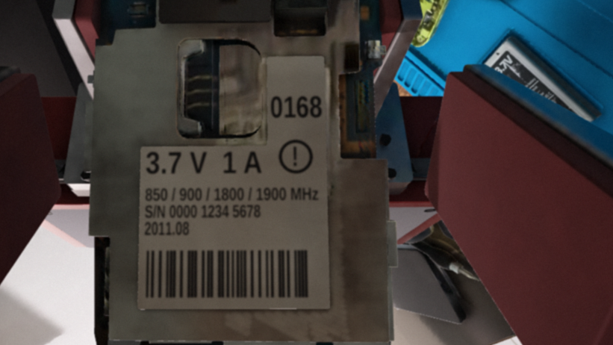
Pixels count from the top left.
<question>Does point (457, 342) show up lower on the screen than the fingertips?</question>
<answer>Yes</answer>
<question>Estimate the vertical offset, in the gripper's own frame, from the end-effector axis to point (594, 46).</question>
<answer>Down 1.8cm</answer>
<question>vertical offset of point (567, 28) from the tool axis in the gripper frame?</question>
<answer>Down 1.2cm</answer>
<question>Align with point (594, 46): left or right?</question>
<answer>Right</answer>
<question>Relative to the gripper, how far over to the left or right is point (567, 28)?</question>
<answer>Right 14.9cm</answer>
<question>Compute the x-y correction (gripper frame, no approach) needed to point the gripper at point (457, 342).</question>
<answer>Right 19.2cm, then down 31.3cm</answer>
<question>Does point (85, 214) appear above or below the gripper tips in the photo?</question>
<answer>Below</answer>
